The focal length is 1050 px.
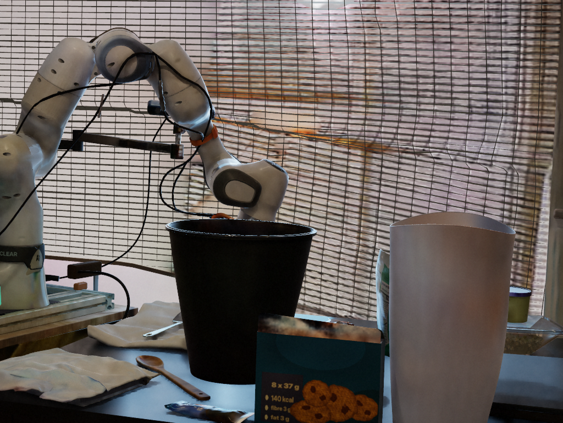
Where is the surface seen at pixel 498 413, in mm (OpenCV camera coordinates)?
(354, 328, 1703)

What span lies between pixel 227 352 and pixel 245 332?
4.8 centimetres

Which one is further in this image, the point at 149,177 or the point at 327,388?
the point at 149,177

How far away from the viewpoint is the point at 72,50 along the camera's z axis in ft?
7.413

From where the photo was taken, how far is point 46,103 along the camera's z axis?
7.441 ft

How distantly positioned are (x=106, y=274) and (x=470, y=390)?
3.980 feet

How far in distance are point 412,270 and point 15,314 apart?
1069 millimetres

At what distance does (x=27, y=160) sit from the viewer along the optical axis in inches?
89.40

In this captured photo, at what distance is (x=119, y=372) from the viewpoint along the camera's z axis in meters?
1.806

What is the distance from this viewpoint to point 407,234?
5.036ft

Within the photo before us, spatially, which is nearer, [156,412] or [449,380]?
[449,380]

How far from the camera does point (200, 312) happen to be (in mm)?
1836

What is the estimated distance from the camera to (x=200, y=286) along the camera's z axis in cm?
182.2

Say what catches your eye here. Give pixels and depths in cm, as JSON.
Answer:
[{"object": "black trash bin", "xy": [264, 265], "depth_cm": 180.2}, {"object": "towel", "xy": [84, 373], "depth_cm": 177.8}, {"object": "white bin", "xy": [430, 360], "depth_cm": 154.4}, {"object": "wooden spoon", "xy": [193, 392], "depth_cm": 175.8}, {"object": "blue snack bar", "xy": [183, 407], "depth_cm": 164.8}]

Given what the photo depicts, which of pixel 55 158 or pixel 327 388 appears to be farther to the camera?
pixel 55 158

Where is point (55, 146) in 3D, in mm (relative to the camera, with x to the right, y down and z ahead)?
(-510, -146, 2362)

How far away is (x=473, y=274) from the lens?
150.1 centimetres

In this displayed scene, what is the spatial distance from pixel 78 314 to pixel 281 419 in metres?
0.965
